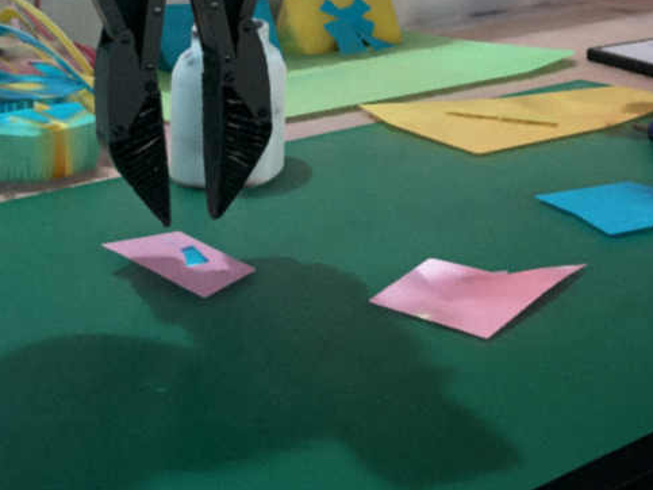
The light green paper sheet at x=387, y=72 is how far from the camera in cm? Digits only.
96.2
In terms of distance from the camera, by what margin does the yellow sheet at x=440, y=122 exceed the paper handbag at x=27, y=150 in cm? Digits only.
12.3
From where this photo was taken, how far away is the blue paper scrap at x=634, y=210 in cm? Digits only.
63.2
Estimate the distance between the camera and the spot at x=531, y=295. Measure in cm. Digits only.
52.0
Please tell me the depth of the pink sheet at x=444, y=288 as seen from the camera. Measure in cm. Digits only.
52.9
